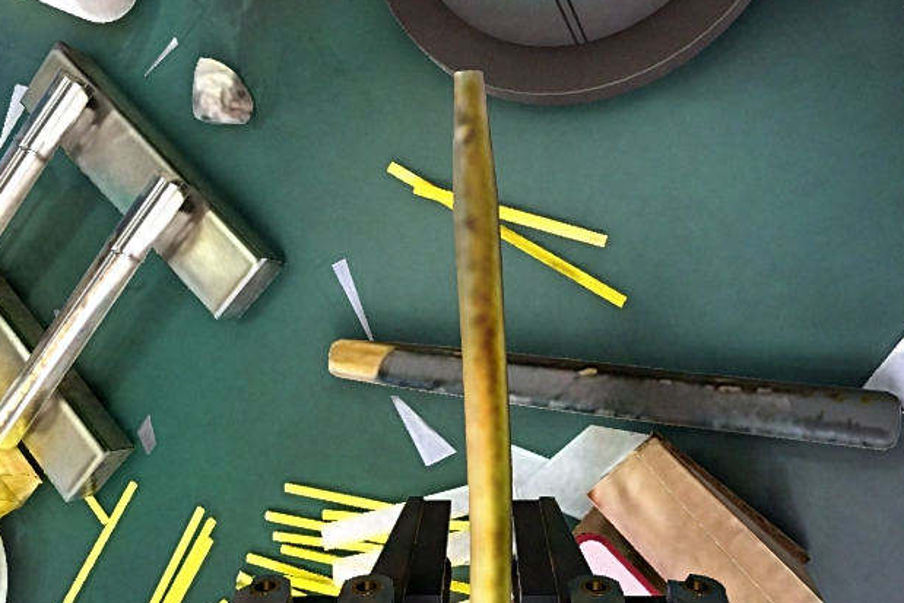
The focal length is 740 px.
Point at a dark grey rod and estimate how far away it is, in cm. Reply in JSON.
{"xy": [811, 409], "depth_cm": 30.7}
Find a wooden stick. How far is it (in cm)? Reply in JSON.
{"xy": [476, 202], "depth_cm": 20.8}
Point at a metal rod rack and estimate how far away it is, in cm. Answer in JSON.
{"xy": [237, 267], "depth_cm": 39.3}
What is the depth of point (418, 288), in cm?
38.4
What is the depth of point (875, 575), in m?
0.312
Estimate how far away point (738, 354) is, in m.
0.334
